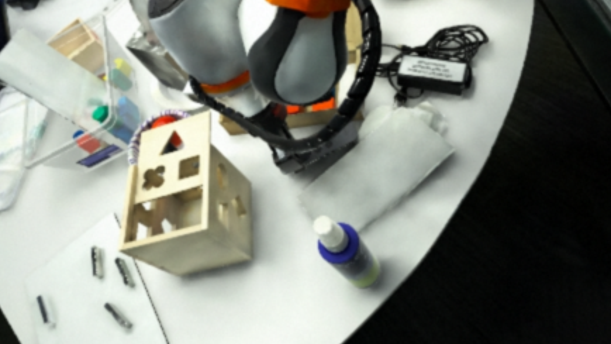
(1) closer one? the spray bottle at pixel (359, 261) / the black power adapter at pixel (448, 78)
Solution: spray bottle
(2) Which one is more in the foreground, pixel (189, 43) or the wooden shape sorter cube at pixel (214, 237)?
Solution: pixel (189, 43)
(3) How far away does pixel (178, 226) sit from the point where this was shot? Give it in m.
Solution: 0.750
(4) Based on this photo, what's the distance between the wooden shape sorter cube at pixel (214, 237) and the spray bottle at pixel (359, 261)? Give it in m.
Solution: 0.207
(5) Distance of pixel (244, 26) from the lens? Give it in m.
Solution: 0.436
(6) Give me the range from the camera to pixel (318, 68). Give it in m.
Solution: 0.403
